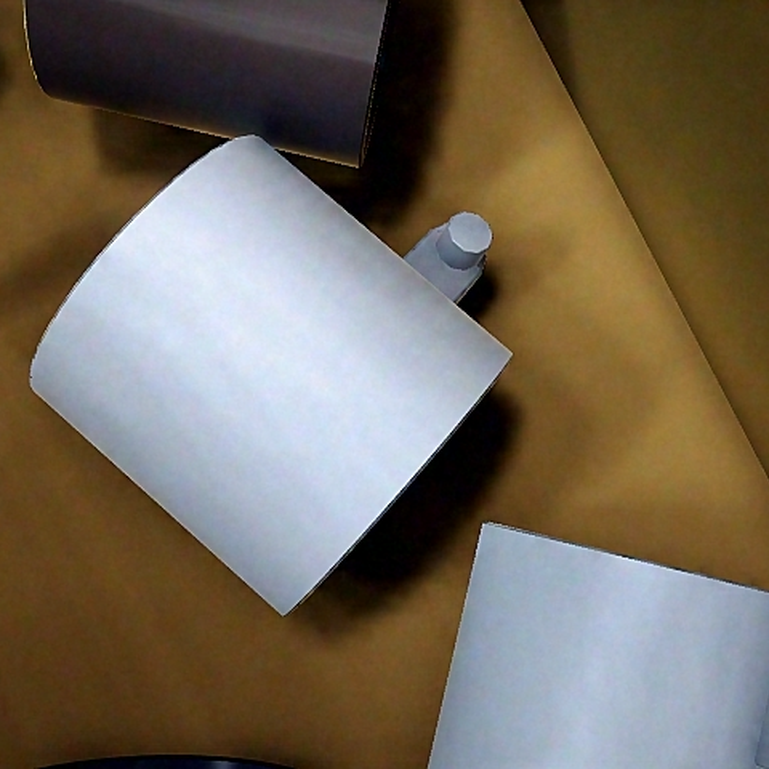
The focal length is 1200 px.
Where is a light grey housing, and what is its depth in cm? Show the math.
Pixel: (204, 346)
Edges: (145, 204), (430, 460)
Size in pixels = √((430 − 145)² + (460 − 204)²) = 383 px
Real size ≈ 5.5 cm
Distance from the camera = focal length × real size ÷ size in pixels = 1200 × 5.5 ÷ 383 = 17.2 cm
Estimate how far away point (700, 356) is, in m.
0.23
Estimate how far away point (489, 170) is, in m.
0.23
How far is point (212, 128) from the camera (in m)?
0.20
